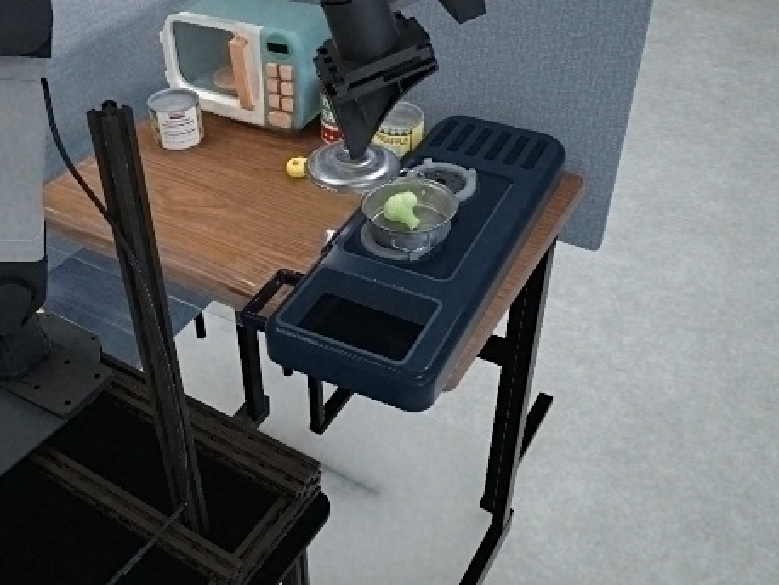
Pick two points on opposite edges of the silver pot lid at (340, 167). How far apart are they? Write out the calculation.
Actual size ≈ 9.1 cm
Endpoints: (304, 167), (399, 167)
Size in the image = 399 − 304 = 95 px
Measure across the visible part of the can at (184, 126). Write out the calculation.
Actual size ≈ 6.3 cm
Endpoints: (153, 130), (202, 125)
Size in the image = √((202 − 153)² + (130 − 125)²) = 49 px
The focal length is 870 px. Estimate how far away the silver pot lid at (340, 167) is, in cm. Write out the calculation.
Depth = focal length × actual size ÷ size in the image = 870 × 9.1 ÷ 95 = 83.3 cm
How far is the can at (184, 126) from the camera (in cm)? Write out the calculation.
Depth = focal length × actual size ÷ size in the image = 870 × 6.3 ÷ 49 = 111.9 cm
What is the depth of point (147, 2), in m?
1.392
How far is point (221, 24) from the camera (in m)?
1.100
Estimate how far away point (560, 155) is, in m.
1.030
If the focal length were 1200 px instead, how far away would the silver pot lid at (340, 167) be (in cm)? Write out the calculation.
Depth = focal length × actual size ÷ size in the image = 1200 × 9.1 ÷ 95 = 114.9 cm
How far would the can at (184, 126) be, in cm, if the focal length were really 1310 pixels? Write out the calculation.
Depth = focal length × actual size ÷ size in the image = 1310 × 6.3 ÷ 49 = 168.4 cm
